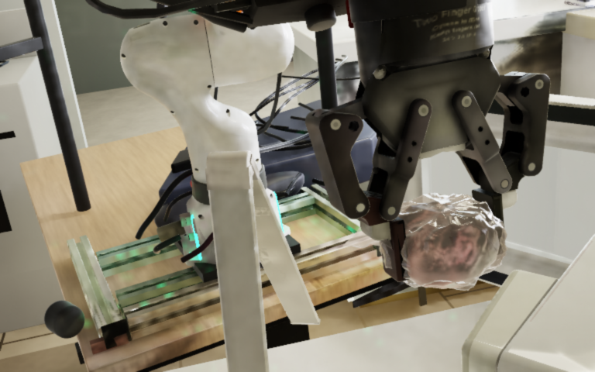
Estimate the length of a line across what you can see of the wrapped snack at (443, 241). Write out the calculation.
True size ≈ 5.6 cm
Endpoints: (404, 241), (504, 241)
Size in pixels = 504 − 404 = 100 px
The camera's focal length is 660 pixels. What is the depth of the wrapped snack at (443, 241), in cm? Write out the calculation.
Distance = focal length × true size / size in pixels = 660 × 5.6 / 100 = 37.0 cm
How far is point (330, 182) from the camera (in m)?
0.360
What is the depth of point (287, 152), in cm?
139.7
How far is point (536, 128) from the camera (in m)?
0.378
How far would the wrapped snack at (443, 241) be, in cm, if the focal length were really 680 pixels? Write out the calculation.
Distance = focal length × true size / size in pixels = 680 × 5.6 / 100 = 38.1 cm
